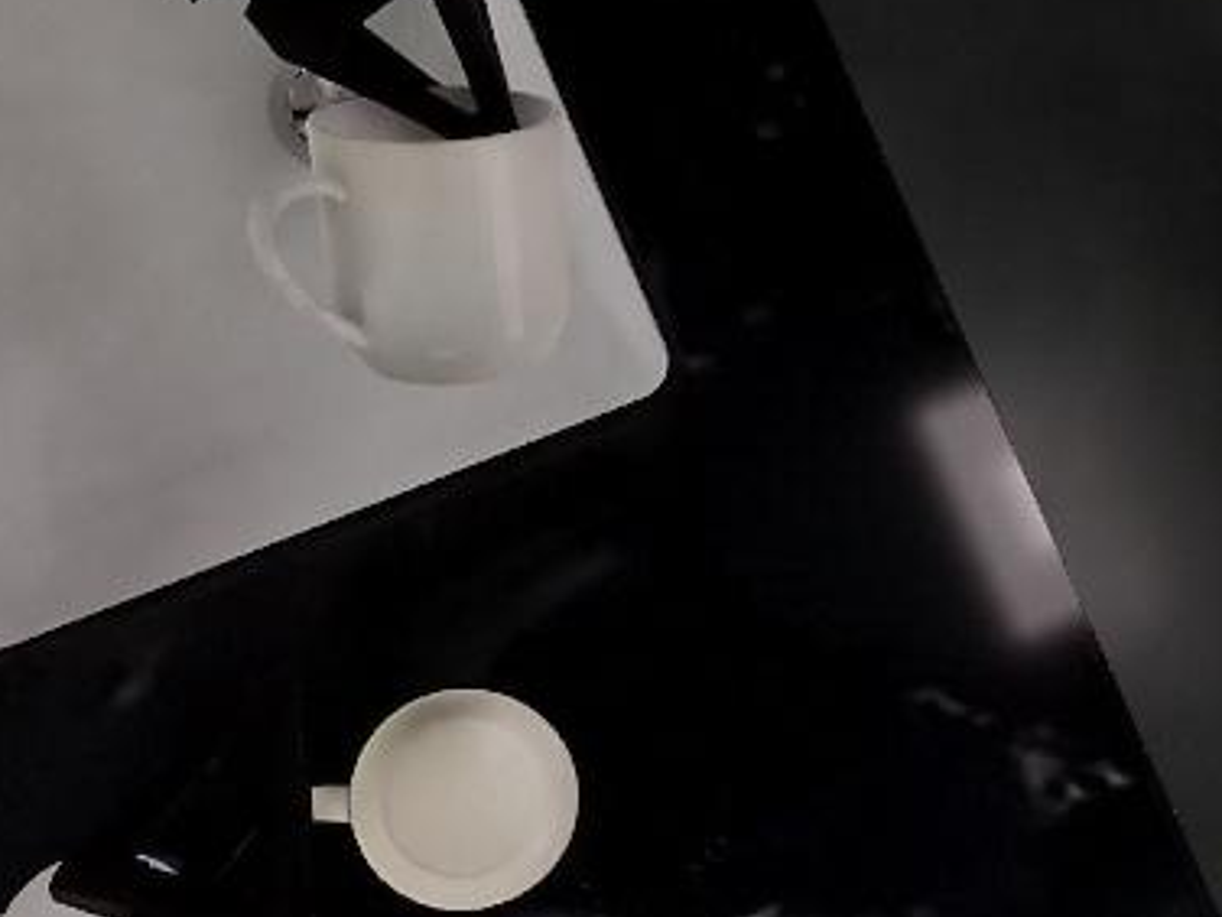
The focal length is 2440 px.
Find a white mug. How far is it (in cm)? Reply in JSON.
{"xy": [443, 824], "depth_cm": 86.3}
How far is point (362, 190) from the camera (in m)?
0.74
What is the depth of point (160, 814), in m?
0.63
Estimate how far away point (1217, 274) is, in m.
1.60
